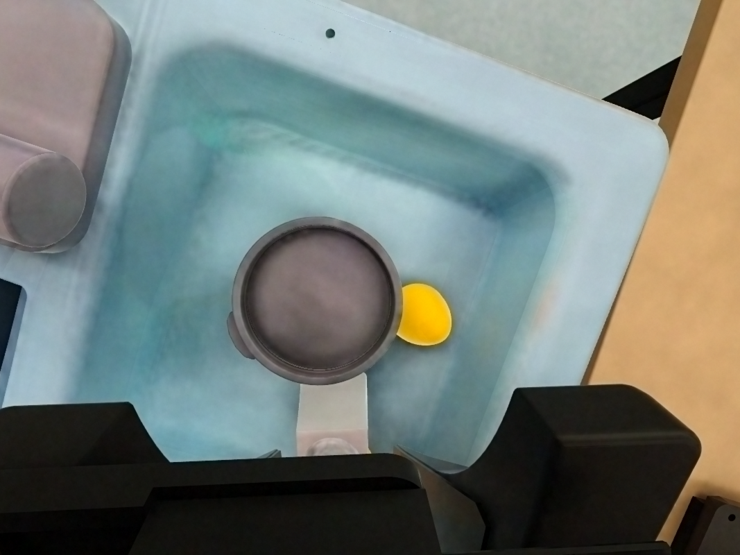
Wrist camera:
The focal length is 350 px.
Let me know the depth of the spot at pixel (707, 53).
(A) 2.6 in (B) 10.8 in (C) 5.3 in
B
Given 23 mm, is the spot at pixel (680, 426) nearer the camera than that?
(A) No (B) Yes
A
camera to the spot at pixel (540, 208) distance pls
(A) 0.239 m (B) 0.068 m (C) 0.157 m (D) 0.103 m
C
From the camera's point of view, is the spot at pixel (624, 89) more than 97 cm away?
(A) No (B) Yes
A
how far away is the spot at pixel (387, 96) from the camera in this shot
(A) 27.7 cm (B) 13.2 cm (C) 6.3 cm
B
